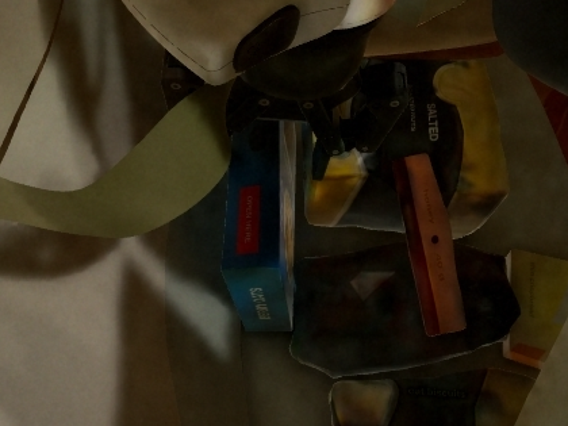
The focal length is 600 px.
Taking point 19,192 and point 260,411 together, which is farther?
point 260,411

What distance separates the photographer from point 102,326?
287 millimetres

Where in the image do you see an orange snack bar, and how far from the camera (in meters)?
[440,272], 0.427 meters

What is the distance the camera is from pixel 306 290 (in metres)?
0.482

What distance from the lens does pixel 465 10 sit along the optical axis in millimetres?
503

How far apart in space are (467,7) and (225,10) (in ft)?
1.134

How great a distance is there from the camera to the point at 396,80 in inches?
13.56

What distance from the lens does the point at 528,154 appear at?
0.568 meters

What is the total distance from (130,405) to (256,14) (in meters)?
0.190

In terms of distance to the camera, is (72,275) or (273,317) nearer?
(72,275)

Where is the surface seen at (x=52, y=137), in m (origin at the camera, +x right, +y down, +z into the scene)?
(-0.107, -0.035, 0.275)

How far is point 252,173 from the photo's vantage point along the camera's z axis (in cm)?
40.6

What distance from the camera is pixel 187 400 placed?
349 mm

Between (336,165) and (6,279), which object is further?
(336,165)

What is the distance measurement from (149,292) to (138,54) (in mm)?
144

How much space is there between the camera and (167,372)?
340 mm

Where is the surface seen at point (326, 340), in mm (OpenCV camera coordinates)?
(32, 97, 456)

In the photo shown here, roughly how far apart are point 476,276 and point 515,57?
0.314m
